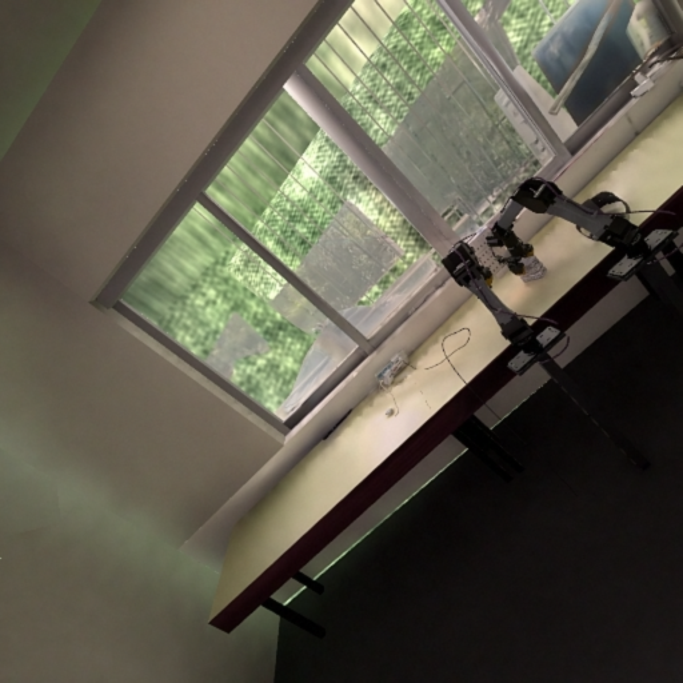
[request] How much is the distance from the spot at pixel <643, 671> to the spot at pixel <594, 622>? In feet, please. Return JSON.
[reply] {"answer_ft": 0.6}
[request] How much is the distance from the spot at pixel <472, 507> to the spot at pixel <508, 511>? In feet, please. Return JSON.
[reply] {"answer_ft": 0.7}
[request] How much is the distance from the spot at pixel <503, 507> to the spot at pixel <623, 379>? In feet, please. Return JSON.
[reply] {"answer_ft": 2.9}
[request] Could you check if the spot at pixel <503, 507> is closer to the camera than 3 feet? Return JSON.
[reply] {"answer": false}
